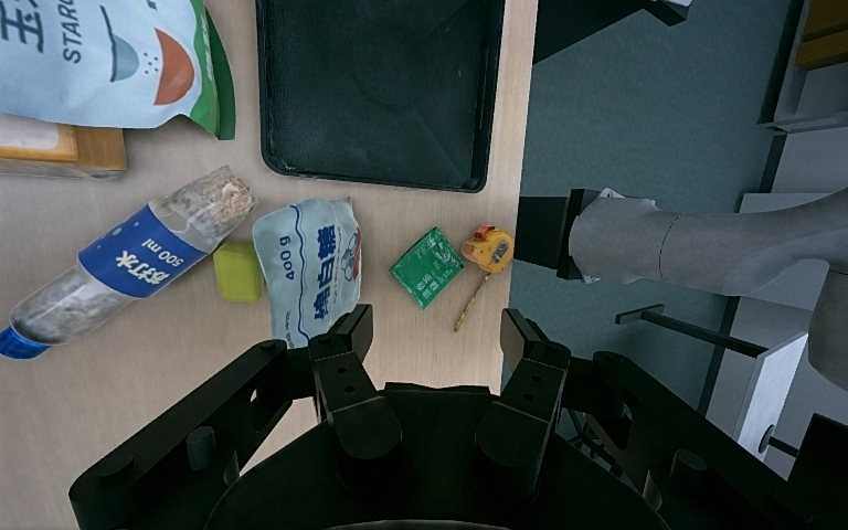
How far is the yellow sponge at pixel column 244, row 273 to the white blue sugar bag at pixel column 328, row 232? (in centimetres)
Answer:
9.5 cm
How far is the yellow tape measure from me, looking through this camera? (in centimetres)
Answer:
42.7 cm
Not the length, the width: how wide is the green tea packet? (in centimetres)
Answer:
9.5 cm
